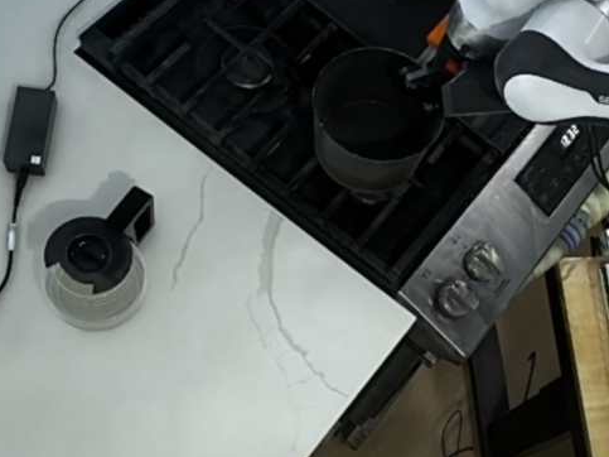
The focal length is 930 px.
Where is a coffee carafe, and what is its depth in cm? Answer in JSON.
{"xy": [91, 265], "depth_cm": 108.4}
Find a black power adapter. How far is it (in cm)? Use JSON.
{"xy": [27, 114], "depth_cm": 118.9}
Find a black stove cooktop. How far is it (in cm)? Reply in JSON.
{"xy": [179, 53], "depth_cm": 127.0}
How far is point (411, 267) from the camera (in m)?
1.272
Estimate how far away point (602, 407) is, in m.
1.498
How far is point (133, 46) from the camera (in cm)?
125.9
